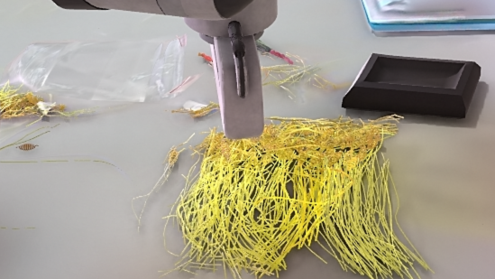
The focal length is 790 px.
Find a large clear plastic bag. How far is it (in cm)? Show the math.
Location: (79, 77)
Edges: (2, 75), (183, 66)
Apparent size = √((183 - 2)² + (75 - 66)²) = 181 px
Physical size ≈ 20.9 cm
Distance = focal length × physical size / apparent size = 790 × 20.9 / 181 = 91.2 cm
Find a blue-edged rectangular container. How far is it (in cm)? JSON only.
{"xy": [454, 25], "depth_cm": 105.2}
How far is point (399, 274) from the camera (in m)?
0.703
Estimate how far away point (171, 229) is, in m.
0.745
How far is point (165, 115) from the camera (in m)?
0.889
